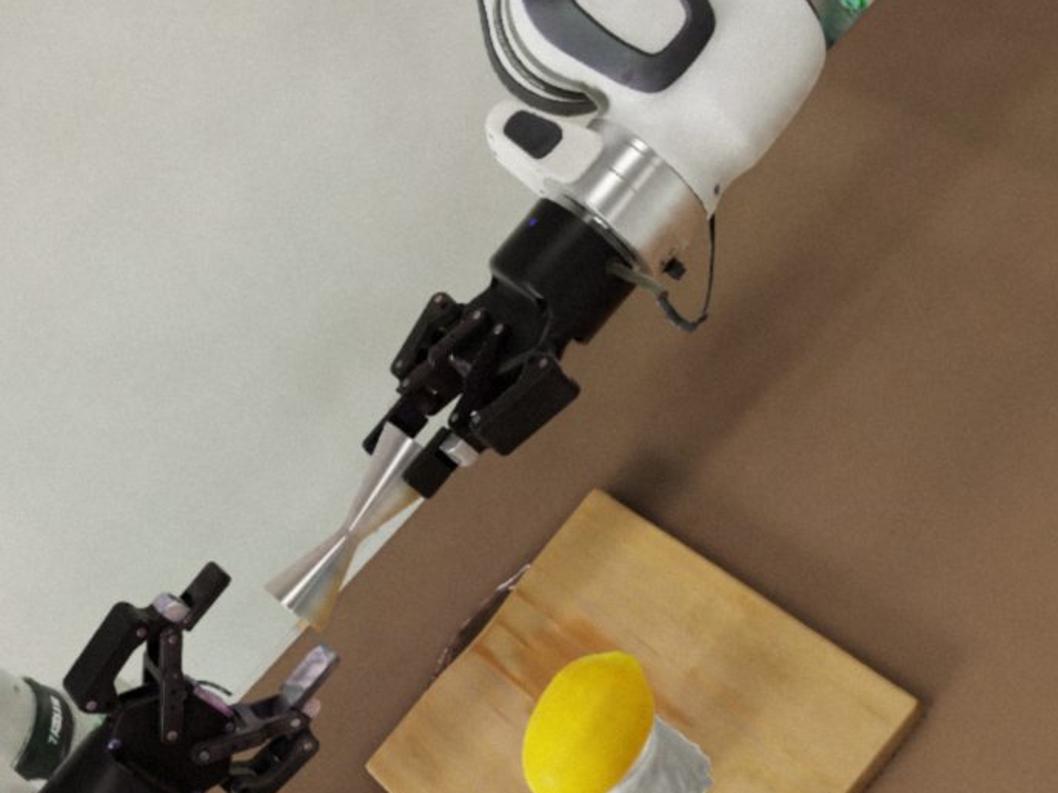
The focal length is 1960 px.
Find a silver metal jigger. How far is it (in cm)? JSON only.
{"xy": [390, 496], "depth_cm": 109.5}
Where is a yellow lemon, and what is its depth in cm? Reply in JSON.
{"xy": [596, 722], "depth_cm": 103.7}
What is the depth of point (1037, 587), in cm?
106.5
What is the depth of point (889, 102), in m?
1.36
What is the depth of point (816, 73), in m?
1.11
